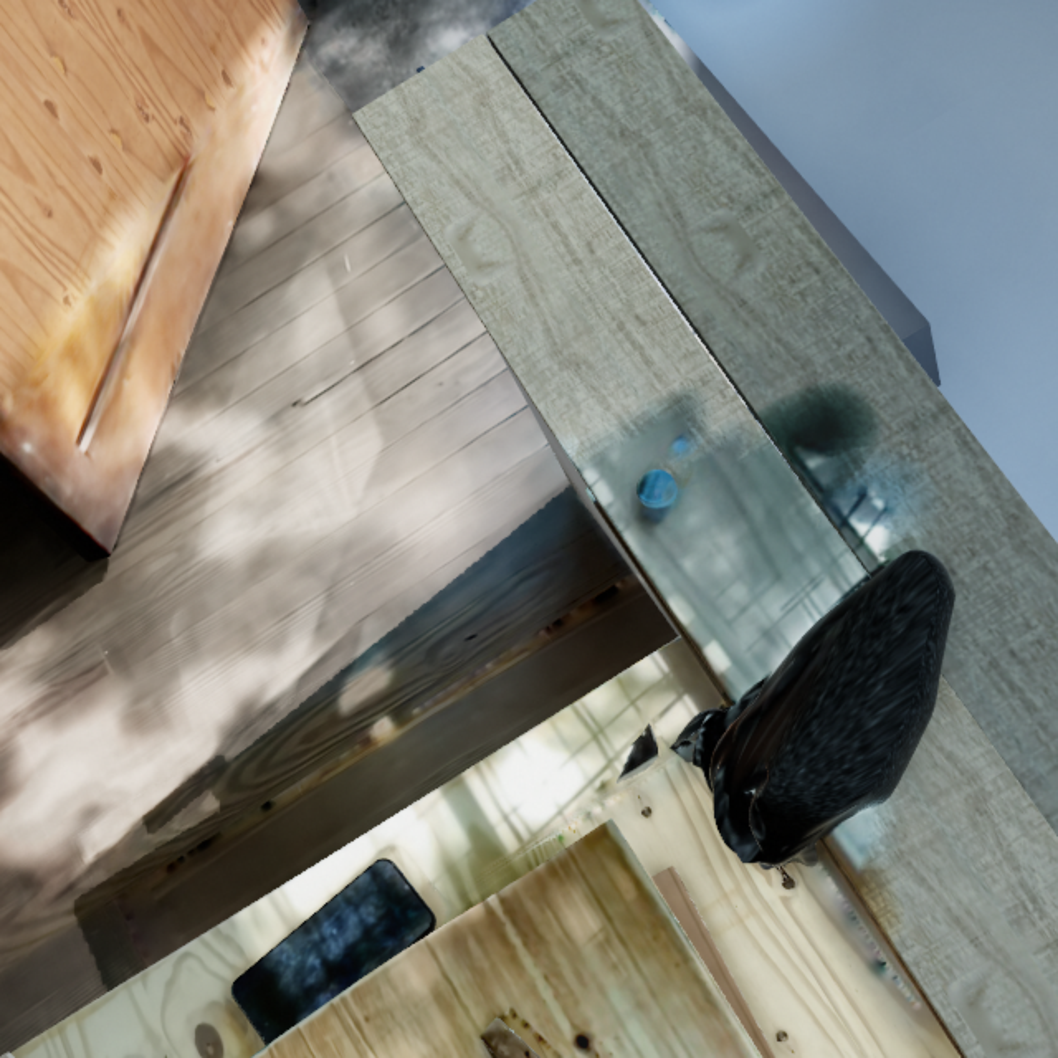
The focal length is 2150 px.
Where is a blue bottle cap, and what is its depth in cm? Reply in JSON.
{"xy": [658, 481], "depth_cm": 172.5}
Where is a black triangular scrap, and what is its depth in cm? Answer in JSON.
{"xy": [645, 743], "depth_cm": 169.2}
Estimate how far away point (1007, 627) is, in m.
1.614
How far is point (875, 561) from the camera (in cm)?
166.3
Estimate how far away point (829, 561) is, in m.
1.673
